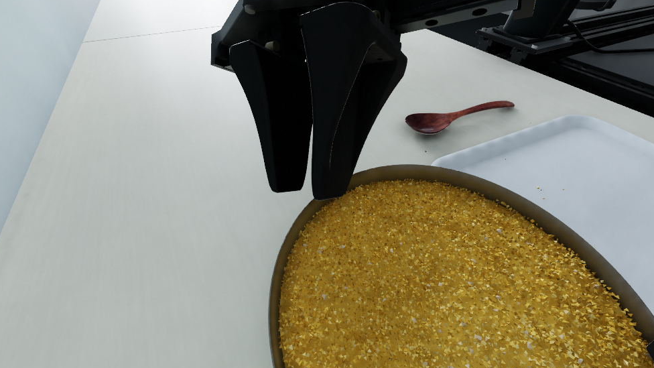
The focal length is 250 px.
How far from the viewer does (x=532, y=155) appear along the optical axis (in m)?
0.272

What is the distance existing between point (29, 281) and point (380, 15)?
0.275m

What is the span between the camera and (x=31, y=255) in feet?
0.604

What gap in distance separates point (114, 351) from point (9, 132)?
0.868 ft

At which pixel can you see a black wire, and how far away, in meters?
(592, 47), 0.501 meters

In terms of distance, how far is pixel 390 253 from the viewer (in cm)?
13.0

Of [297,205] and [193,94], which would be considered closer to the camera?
[297,205]

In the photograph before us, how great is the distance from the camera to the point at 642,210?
0.223 meters

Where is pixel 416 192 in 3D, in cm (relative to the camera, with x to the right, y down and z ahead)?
(5.4, 0.5, 15.1)

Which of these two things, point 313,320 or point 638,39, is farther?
point 638,39

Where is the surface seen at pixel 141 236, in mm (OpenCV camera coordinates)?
(-150, 42, 198)

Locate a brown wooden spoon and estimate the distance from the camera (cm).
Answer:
(414, 123), 30.5 cm

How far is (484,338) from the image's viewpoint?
0.100 meters

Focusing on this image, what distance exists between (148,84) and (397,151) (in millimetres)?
384

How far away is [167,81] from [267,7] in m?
0.373

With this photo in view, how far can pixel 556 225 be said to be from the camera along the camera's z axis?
0.129 meters

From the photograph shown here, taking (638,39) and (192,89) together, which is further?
(638,39)

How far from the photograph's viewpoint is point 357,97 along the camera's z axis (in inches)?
4.71

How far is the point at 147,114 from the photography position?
0.318 metres
